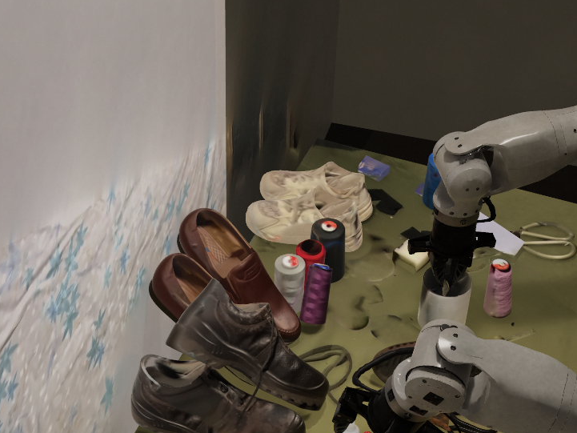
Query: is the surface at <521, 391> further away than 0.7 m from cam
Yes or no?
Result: yes
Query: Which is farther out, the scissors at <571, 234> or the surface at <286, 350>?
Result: scissors at <571, 234>
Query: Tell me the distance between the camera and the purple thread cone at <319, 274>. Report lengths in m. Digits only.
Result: 2.00
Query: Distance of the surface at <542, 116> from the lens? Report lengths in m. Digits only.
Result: 1.82
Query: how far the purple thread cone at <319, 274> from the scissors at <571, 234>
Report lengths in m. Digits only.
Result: 0.55
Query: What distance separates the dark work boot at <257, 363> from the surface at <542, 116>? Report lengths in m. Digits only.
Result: 0.59
